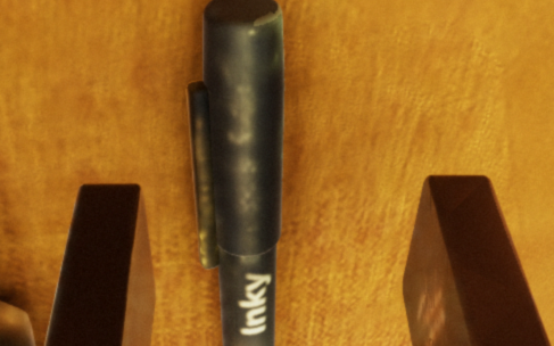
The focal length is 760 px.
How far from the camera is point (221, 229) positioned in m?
0.151

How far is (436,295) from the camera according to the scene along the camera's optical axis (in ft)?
0.273

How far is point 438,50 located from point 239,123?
4.6 cm

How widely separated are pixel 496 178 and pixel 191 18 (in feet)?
0.271

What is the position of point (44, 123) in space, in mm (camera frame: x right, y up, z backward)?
(-43, 9, -141)

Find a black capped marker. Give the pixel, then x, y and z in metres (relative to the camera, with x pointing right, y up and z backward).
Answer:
(248, 199), at (-0.005, -0.005, -0.144)

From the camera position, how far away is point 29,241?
156 mm

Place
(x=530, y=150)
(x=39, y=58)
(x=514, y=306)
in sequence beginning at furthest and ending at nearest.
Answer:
(x=530, y=150) > (x=39, y=58) > (x=514, y=306)

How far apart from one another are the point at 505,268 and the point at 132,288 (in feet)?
0.123

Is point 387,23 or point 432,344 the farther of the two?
point 387,23

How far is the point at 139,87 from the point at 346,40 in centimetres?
4.0

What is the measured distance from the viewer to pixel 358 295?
190 mm

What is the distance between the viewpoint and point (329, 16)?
14.3cm

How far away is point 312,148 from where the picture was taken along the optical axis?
0.524ft

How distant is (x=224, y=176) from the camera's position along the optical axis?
0.142 m

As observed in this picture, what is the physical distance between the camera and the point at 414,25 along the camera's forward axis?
0.149 metres

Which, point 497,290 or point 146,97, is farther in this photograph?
point 146,97

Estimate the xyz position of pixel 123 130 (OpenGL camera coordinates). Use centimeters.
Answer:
(-3.0, 0.8, -14.6)
